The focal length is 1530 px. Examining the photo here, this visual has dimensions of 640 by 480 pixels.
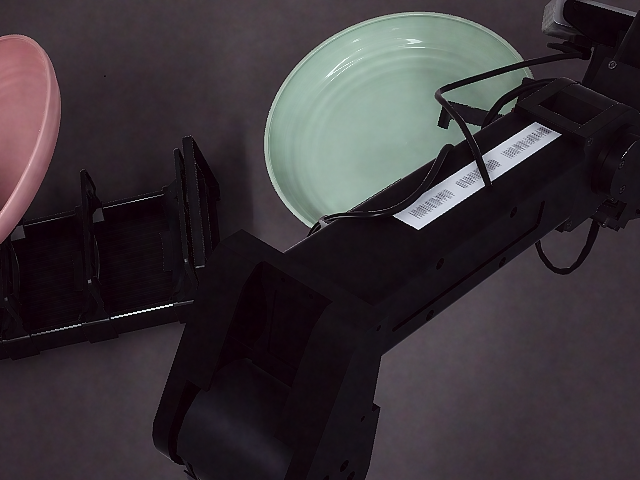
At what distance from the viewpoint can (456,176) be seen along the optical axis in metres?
0.74

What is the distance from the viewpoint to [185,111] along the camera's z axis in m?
1.28

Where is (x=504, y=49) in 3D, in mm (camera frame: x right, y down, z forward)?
(132, -136, 1095)

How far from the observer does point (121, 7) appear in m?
1.35

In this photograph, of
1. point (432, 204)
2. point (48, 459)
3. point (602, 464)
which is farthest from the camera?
point (48, 459)

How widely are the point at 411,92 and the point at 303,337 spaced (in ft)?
1.57

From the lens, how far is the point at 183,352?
68.4cm

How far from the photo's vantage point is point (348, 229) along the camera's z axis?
2.289ft

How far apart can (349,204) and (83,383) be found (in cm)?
26.1

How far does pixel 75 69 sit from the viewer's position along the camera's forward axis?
4.364ft

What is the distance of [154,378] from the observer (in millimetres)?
1167

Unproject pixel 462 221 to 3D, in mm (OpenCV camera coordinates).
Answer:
(66, -9, 712)

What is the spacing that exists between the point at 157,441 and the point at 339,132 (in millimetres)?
457

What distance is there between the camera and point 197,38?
1.32 m

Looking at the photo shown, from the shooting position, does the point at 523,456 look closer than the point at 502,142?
No

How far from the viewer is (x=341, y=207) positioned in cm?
108.5

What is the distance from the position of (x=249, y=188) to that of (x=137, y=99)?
143 millimetres

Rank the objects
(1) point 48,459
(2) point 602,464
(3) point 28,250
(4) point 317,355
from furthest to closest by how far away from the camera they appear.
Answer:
(3) point 28,250 → (1) point 48,459 → (2) point 602,464 → (4) point 317,355

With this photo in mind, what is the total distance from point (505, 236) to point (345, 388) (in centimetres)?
14.9

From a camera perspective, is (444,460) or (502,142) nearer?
(502,142)

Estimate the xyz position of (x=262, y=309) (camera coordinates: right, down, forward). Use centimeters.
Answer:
(-2.6, 3.1, 69.1)

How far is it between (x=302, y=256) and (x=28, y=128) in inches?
18.12

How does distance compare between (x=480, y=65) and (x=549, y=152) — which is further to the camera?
(x=480, y=65)
